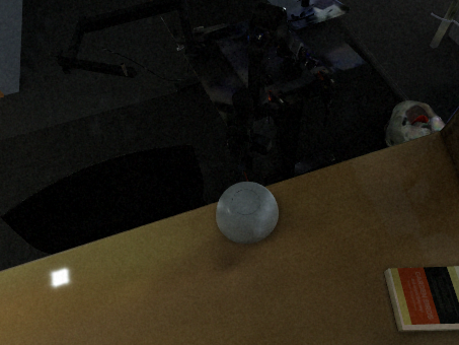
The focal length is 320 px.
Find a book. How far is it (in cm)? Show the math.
Location: (423, 294)
Edge pixels: (444, 267), (446, 330)
Size in the image = sqrt((446 - 444)^2 + (330 - 267)^2) = 63 px
True size: about 13.5 cm
Distance from the camera = focal length * true size / size in the image = 320 * 13.5 / 63 = 68.6 cm
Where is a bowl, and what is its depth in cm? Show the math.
Location: (240, 204)
Edge pixels: (215, 212), (278, 212)
Size in the image = 278 - 215 = 63 px
True size: about 16.0 cm
Distance from the camera = focal length * true size / size in the image = 320 * 16.0 / 63 = 81.3 cm
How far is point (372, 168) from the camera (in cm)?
91.2
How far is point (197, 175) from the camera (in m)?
0.89
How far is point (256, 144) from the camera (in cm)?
91.0
